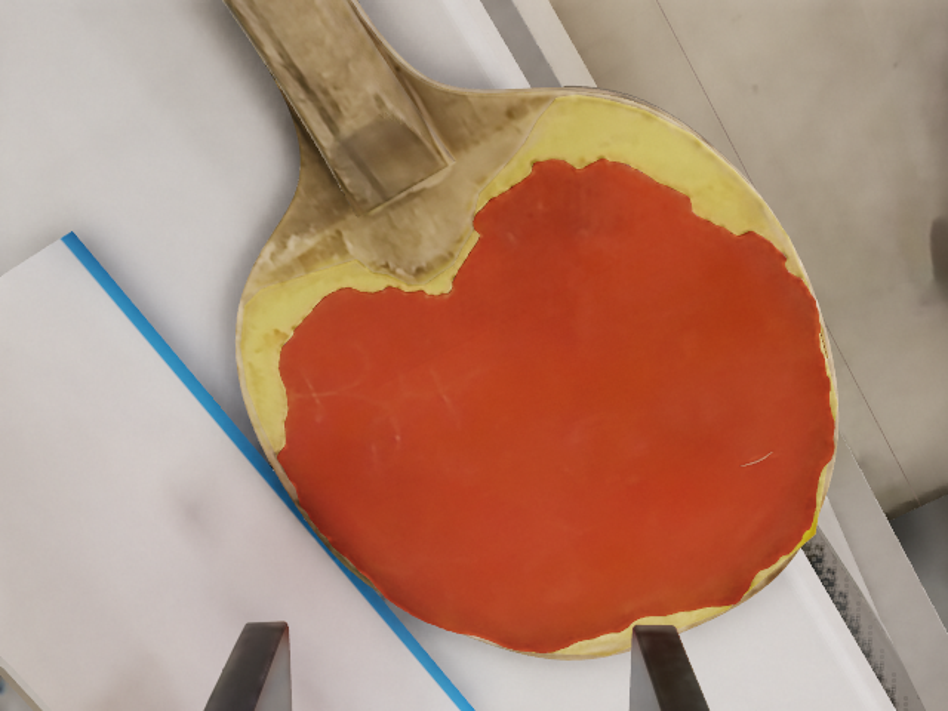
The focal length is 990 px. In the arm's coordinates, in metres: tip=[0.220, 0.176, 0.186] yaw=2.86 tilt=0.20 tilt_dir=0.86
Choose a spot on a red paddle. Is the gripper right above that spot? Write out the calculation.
Red paddle: at (529, 400)
Going straight down, the gripper lands at: (495, 405)
Offset right in the image ≈ 0.009 m
Offset up in the image ≈ 0.002 m
Image right, in the arm's axes = (cos(yaw), sin(yaw)) = (cos(2.86), sin(2.86)) = (-0.961, 0.278)
Image up, in the arm's axes = (-sin(yaw), cos(yaw)) = (-0.278, -0.961)
Move = offset right × image right + offset up × image up = 0.009 × (-0.961, 0.278) + 0.002 × (-0.278, -0.961) = (-0.009, 0.001) m
Goal = tip + move = (0.220, 0.176) + (-0.009, 0.001) = (0.211, 0.177) m
Length of the move = √((-0.009)² + 0.001²) = 0.009 m
Lined up (within 0.02 m)? 0.009 < 0.02, so yes
